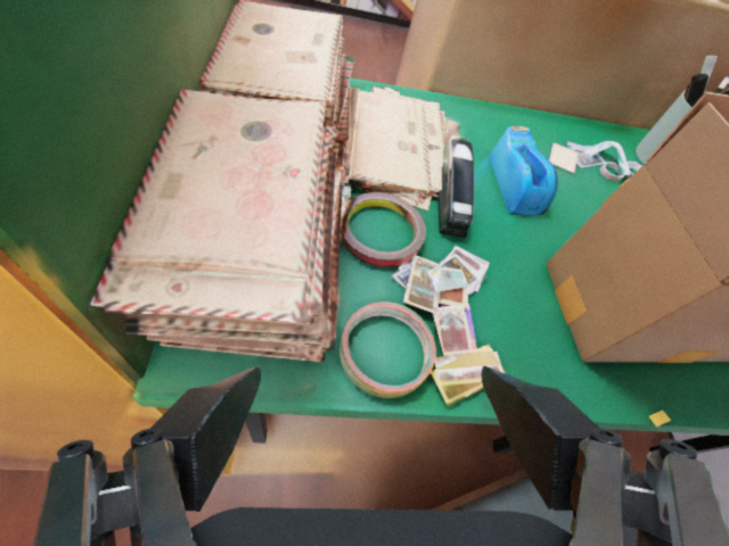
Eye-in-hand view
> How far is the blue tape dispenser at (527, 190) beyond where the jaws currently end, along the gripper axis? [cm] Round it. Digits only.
33
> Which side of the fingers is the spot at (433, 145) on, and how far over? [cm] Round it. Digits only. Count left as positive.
-9
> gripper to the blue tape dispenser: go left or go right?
right
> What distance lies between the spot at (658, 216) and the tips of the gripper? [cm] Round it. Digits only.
30
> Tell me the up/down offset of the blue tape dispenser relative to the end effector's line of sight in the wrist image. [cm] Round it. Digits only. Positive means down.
-9
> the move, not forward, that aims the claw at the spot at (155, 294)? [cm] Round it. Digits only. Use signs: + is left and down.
[+13, -1]
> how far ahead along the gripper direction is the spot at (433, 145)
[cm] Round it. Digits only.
39
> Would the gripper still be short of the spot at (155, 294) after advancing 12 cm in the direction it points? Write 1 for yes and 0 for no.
0
